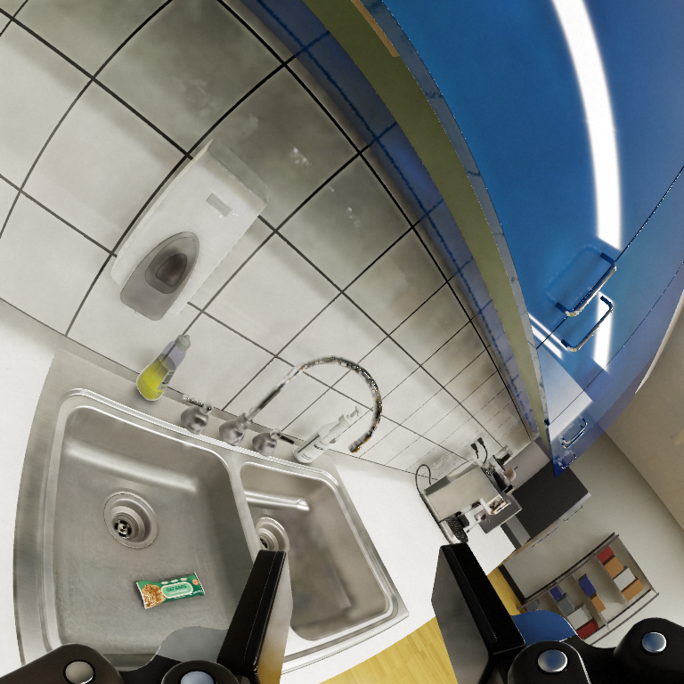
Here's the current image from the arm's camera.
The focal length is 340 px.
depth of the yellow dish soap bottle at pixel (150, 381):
561 mm.
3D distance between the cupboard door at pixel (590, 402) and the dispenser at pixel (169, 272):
1136 mm.
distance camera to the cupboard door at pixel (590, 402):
842 mm.
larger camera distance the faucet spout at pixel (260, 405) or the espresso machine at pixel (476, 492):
The espresso machine.
